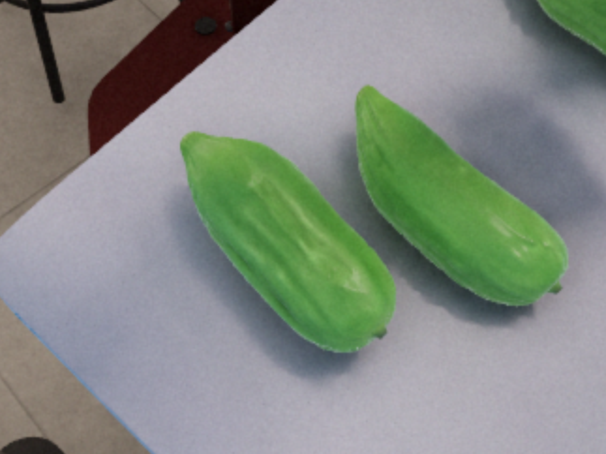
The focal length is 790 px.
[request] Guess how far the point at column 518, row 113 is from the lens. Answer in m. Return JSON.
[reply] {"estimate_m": 0.443}
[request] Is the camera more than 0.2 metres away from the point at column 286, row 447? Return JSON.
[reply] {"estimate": true}
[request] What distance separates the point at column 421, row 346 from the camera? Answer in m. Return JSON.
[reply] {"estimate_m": 0.376}
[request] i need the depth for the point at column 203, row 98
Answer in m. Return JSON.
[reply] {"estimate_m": 0.450}
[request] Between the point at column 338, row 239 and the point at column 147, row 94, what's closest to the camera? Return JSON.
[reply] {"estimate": "point at column 338, row 239"}
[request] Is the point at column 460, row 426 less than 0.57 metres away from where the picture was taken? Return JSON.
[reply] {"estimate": true}
